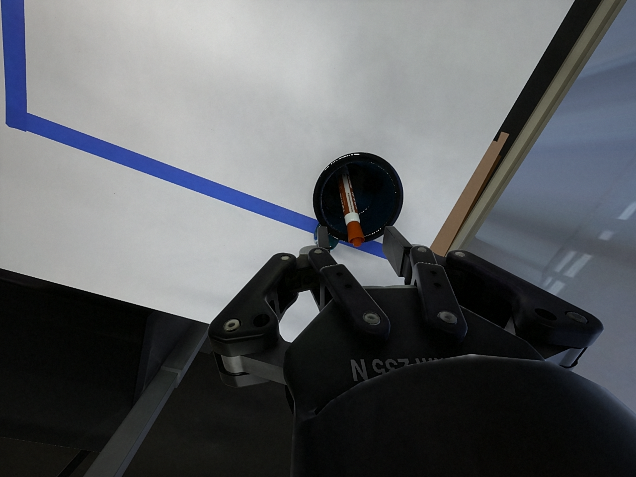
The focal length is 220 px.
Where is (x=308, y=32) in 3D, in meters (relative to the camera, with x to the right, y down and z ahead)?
(-0.011, -0.255, 0.269)

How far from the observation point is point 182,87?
283 mm

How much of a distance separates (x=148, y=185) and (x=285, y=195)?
20.3 cm

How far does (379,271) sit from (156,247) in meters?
0.377

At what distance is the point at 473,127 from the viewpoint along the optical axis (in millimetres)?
312

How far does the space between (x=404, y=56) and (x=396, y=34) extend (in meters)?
0.027

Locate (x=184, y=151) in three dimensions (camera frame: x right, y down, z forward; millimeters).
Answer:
(-189, -124, 308)

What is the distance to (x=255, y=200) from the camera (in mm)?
335

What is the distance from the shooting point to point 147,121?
29.4cm

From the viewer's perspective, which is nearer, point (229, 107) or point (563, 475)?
point (563, 475)

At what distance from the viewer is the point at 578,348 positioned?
7.7cm

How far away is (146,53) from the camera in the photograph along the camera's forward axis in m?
0.270

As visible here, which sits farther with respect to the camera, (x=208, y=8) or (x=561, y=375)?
(x=208, y=8)

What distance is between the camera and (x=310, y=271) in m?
0.120

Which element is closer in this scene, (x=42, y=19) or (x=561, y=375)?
(x=561, y=375)

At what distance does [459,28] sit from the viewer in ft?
0.896

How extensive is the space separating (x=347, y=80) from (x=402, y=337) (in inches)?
12.74
